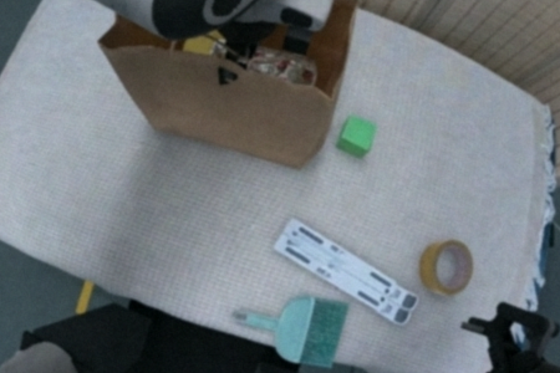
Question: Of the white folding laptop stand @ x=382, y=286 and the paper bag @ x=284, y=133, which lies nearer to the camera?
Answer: paper bag

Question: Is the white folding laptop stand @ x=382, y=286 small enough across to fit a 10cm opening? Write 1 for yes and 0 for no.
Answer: 1

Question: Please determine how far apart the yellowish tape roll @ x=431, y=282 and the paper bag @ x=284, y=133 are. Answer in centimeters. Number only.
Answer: 36.9

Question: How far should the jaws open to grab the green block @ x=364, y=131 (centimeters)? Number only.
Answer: 5.8

